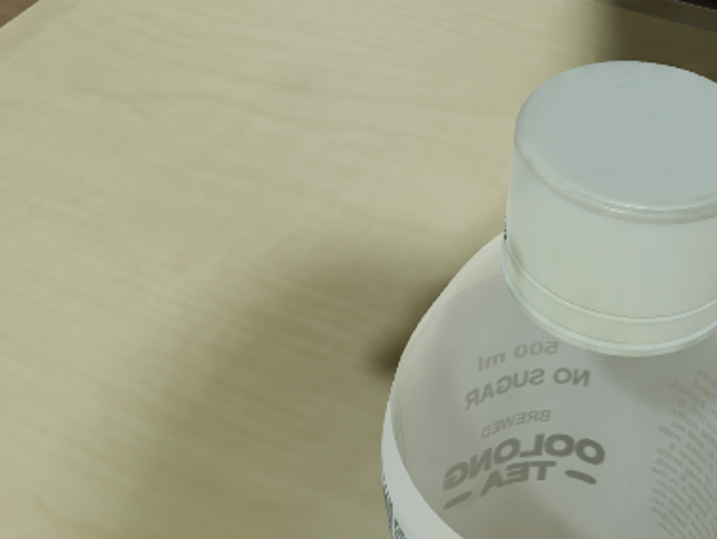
What's the depth to the point at (393, 520)?
[A] 12 inches [B] 22 inches [C] 41 inches [D] 7 inches
Answer: [D]
Between the point at (57, 524) and the point at (680, 245), which is further from where the shot was taken?
[A] the point at (57, 524) [B] the point at (680, 245)
Answer: [A]
Which one is more distant from the lens: the point at (368, 511) or the point at (382, 188)?
[A] the point at (368, 511) [B] the point at (382, 188)
Answer: [B]
distance camera the point at (63, 249)
[A] 8 inches [B] 4 inches [C] 17 inches [D] 34 inches
Answer: [C]
How much is the distance from the point at (480, 156) to the point at (57, 524)?
[A] 9 inches [B] 4 inches
Answer: [A]
